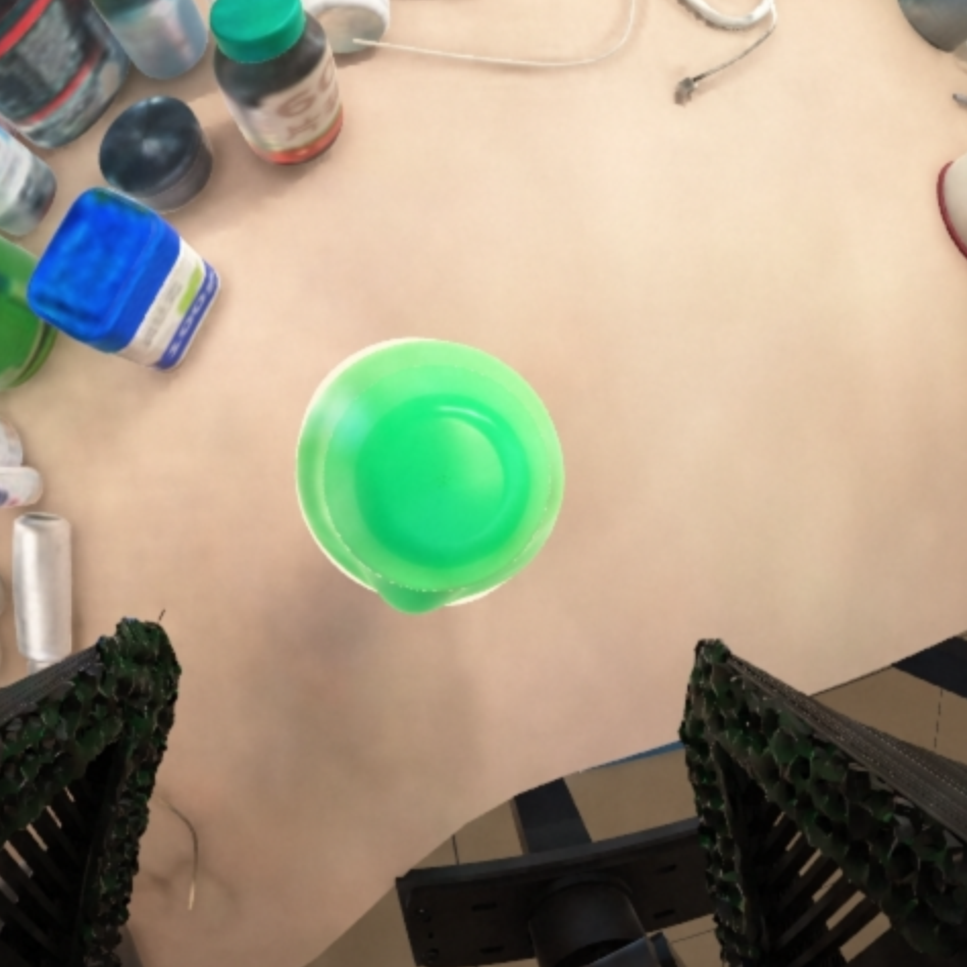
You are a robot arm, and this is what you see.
> left/right distance from the fingertips to the low black jar seen at column 137, row 160
Left by 15.5 centimeters
> Relative to my fingertips, how far to the side is the silver container?
Left by 21.1 centimeters
> How far do the fingertips need to slide left or right to match up with point column 205, row 298?
Left by 11.9 centimeters
